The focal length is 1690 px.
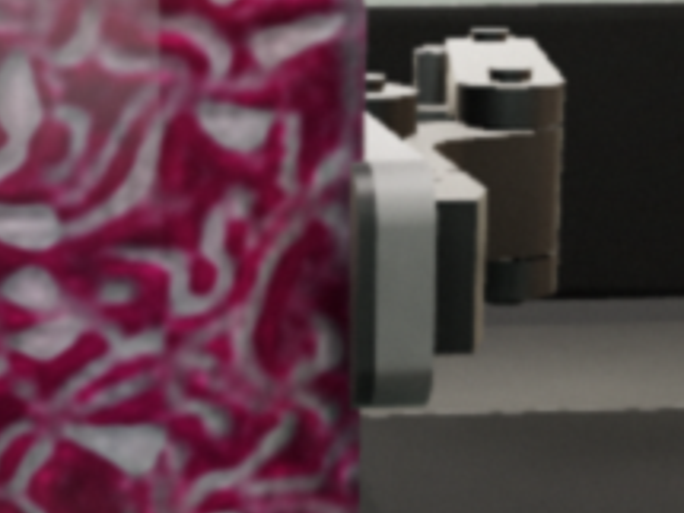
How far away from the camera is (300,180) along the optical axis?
0.144 meters

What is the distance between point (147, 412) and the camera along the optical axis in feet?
0.472

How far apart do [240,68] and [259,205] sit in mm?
12

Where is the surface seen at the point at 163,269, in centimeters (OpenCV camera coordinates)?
(-1.5, 0.1, 14.1)

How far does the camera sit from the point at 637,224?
174.6 cm

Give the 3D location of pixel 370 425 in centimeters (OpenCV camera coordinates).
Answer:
(2.8, 16.7, 168.8)

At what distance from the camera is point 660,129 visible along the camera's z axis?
1.728 metres

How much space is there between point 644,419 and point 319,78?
5.319 feet

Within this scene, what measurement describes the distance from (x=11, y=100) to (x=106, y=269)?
16 millimetres

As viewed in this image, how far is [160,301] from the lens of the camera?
0.465 ft

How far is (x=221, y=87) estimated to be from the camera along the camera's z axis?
14.0cm

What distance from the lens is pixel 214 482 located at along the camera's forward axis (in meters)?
0.147

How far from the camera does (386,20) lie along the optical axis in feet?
5.471

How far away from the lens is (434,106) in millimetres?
230

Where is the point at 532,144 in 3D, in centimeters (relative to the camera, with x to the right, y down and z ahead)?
(2.1, -1.2, 19.0)
